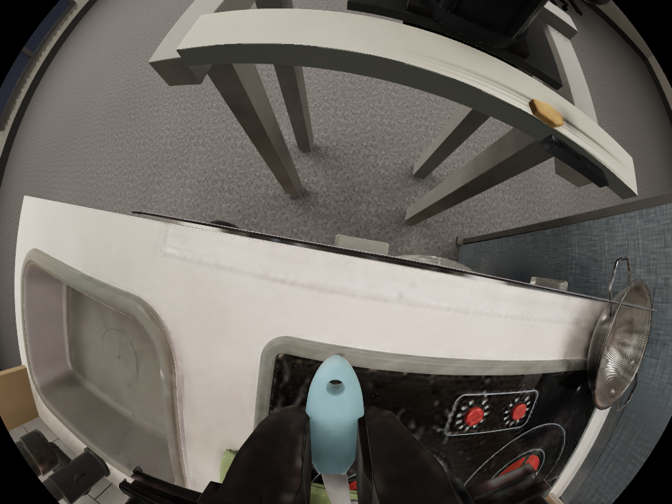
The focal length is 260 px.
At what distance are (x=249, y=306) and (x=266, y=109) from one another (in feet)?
1.059

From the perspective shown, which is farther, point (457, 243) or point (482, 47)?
point (457, 243)

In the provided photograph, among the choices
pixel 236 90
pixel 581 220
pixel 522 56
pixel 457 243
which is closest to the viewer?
pixel 522 56

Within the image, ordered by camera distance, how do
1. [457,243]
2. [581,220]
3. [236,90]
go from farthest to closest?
[457,243]
[581,220]
[236,90]

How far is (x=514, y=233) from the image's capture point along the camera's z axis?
48.1cm

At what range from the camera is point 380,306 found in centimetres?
12.2

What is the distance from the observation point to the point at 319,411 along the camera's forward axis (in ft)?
0.217

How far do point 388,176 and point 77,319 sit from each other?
2.676 ft

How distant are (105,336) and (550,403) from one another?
0.394 meters

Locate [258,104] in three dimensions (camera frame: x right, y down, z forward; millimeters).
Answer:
(-105, -201, 302)

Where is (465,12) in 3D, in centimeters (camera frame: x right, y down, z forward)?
(7.4, -13.7, 8.8)

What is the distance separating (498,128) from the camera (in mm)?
785

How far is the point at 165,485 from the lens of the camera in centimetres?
3.3

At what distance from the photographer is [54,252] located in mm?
124

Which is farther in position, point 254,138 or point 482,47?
point 254,138

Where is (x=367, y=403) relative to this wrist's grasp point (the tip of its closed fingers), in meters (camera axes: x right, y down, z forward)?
(0.017, 0.016, 0.042)

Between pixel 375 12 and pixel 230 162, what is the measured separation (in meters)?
0.782

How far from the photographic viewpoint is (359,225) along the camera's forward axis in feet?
2.517

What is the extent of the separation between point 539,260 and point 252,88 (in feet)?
1.799

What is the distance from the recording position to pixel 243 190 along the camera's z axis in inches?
30.46

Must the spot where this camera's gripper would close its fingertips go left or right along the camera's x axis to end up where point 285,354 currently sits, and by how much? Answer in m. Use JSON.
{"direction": "left", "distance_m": 0.024}

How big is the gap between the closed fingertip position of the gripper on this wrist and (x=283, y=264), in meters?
0.078

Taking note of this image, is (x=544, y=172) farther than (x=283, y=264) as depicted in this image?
Yes

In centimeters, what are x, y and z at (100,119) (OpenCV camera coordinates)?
(-121.6, -68.5, 79.9)

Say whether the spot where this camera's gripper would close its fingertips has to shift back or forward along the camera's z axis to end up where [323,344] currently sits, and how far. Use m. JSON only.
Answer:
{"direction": "forward", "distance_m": 0.045}

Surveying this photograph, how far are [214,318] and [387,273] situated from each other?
91 mm

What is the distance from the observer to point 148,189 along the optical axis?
777 millimetres
